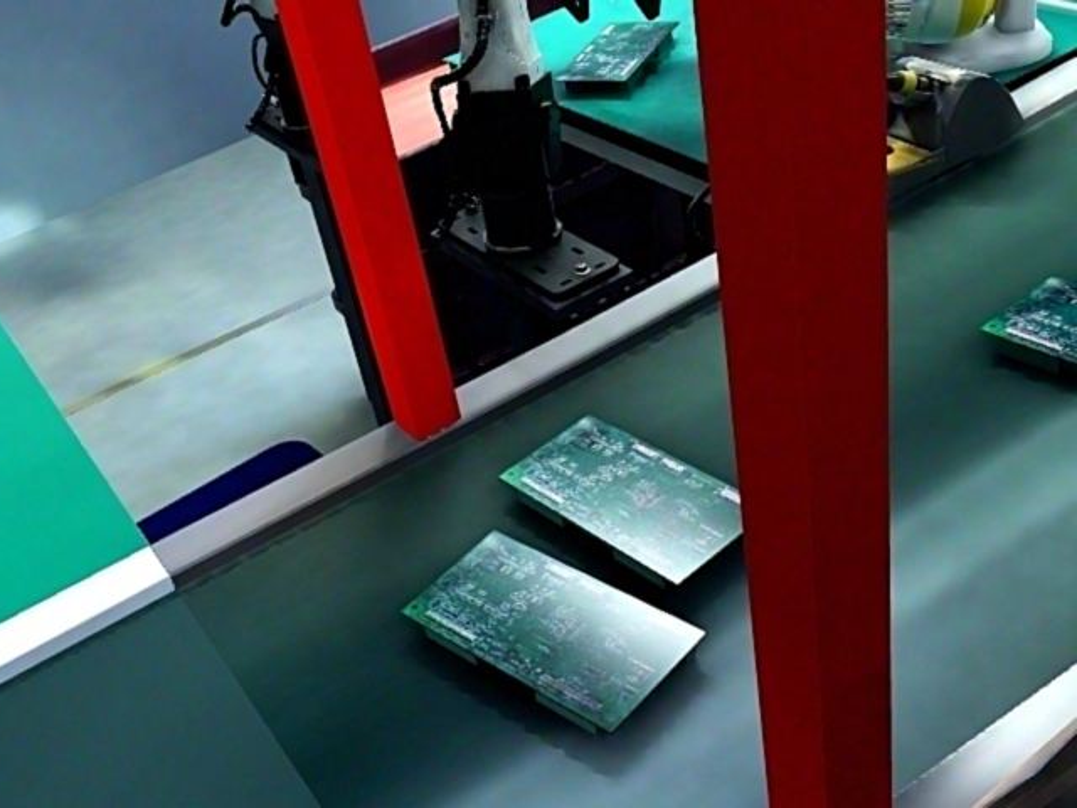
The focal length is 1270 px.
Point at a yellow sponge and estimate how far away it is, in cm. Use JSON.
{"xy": [896, 150], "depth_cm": 108.3}
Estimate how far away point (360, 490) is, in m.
0.913
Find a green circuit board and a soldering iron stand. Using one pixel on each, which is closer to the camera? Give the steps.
Green circuit board: pixel (606, 56), depth ≈ 142.7 cm
Soldering iron stand: pixel (971, 105), depth ≈ 106.0 cm
Compare the depths: 106.0 < 142.7
Closer: soldering iron stand
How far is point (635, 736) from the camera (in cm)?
68.8
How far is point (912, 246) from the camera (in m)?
1.022
